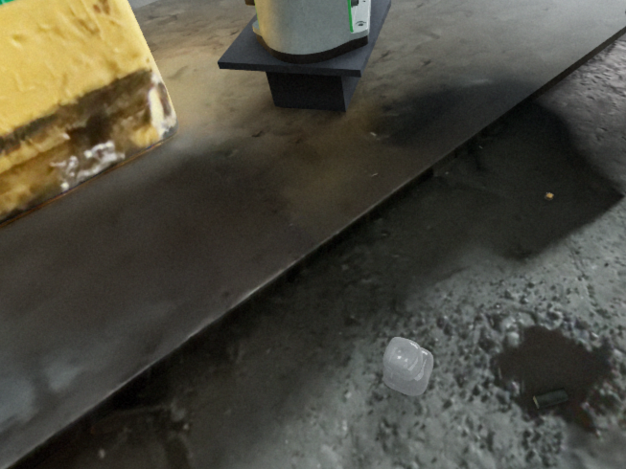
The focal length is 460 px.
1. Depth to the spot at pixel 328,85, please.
From the viewpoint of this photo, the spot at pixel 328,85 is 74.9 centimeters away.
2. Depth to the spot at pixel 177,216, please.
From the viewpoint of this photo, the spot at pixel 177,216 is 68.5 centimeters away.
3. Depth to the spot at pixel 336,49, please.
From the viewpoint of this photo, the spot at pixel 336,49 is 67.1 centimeters away.
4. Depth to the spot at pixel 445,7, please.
From the viewpoint of this photo, the spot at pixel 445,7 is 98.6 centimeters away.
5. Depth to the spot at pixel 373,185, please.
From the viewpoint of this photo, the spot at pixel 373,185 is 65.7 centimeters away.
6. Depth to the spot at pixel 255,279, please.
From the viewpoint of this photo, the spot at pixel 255,279 is 58.6 centimeters away.
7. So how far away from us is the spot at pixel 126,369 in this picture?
In camera coordinates, the spot at pixel 126,369 has a depth of 53.7 centimeters.
